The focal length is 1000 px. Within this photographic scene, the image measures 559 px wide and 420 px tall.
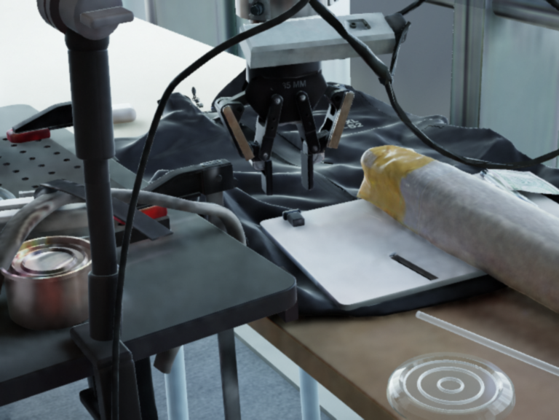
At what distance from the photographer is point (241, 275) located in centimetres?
74.0

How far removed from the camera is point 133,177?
941 millimetres

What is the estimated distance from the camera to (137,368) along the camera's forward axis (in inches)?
46.11

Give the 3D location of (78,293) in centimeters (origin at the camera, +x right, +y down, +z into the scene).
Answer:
(-13.5, 5.6, 67.0)

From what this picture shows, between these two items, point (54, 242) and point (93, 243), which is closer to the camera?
point (93, 243)

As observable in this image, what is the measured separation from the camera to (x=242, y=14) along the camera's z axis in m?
0.927

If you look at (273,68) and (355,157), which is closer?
(273,68)

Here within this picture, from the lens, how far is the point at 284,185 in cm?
114.0

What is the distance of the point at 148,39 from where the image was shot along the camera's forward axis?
6.344 feet

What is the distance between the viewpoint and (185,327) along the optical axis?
2.217 ft

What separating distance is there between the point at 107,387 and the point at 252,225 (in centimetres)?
42.5

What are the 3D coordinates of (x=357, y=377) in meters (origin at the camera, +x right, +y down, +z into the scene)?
(0.062, 0.132, 0.788)

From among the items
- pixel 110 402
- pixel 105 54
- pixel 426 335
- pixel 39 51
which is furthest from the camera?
pixel 39 51

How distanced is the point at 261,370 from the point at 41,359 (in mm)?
1503

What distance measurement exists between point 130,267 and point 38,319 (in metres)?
0.107

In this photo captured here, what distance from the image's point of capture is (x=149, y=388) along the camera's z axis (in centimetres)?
119.1

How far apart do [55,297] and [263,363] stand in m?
1.510

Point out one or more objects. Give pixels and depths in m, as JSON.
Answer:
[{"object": "long tube", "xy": [393, 179], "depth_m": 1.002}, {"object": "white board", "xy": [363, 245], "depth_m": 0.977}, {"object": "drinking straw", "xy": [522, 358], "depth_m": 0.797}]
